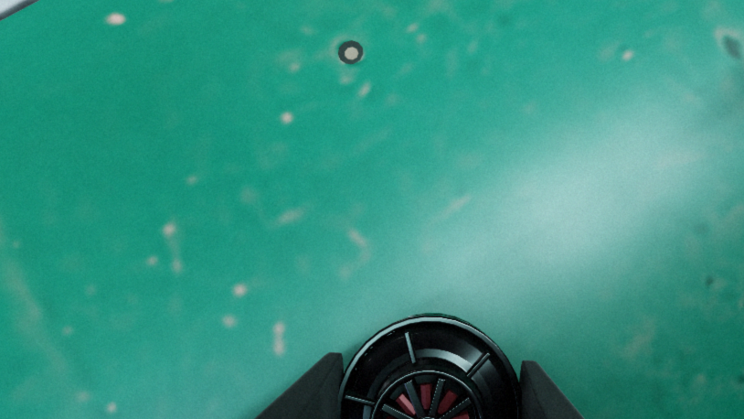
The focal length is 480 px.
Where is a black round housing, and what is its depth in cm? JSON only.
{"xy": [435, 415], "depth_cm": 8.7}
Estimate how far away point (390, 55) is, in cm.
15.9
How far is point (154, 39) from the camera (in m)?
0.16
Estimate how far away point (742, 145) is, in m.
0.15
